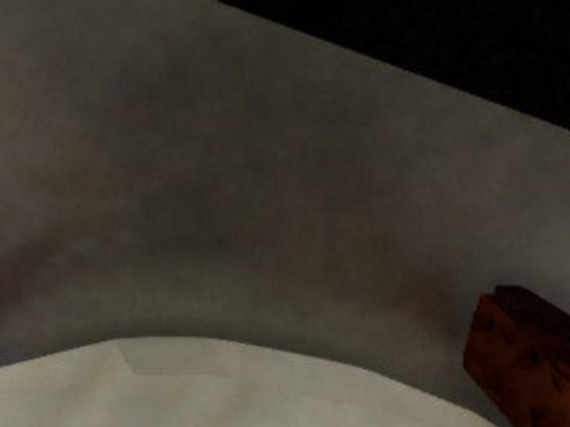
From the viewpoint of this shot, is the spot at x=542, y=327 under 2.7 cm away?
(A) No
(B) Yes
A
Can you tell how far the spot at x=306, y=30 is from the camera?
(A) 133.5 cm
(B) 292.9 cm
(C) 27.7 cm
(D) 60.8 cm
D
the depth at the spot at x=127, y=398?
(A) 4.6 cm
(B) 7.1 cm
A
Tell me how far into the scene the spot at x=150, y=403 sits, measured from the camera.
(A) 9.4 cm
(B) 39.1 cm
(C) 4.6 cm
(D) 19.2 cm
C
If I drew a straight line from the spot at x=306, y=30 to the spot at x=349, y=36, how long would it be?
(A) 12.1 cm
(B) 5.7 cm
B
